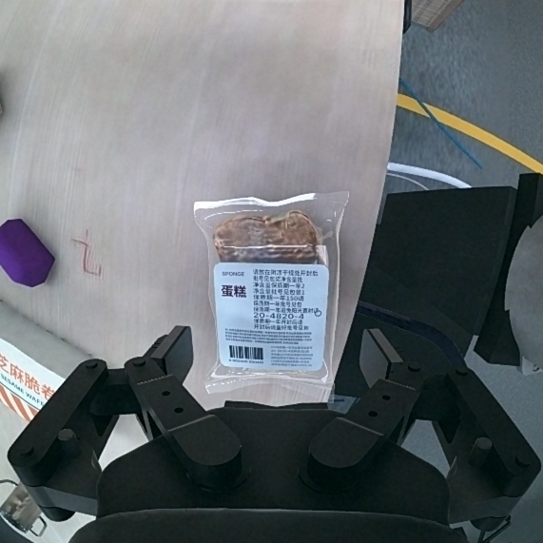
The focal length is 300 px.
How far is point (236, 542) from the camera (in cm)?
2.1
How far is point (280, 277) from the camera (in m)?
0.172
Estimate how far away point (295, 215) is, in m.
0.181
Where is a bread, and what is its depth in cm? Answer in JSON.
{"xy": [256, 295], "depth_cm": 17.5}
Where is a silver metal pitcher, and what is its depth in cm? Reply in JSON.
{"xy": [17, 506], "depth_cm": 27.3}
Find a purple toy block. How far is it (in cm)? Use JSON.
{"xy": [19, 261], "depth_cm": 19.2}
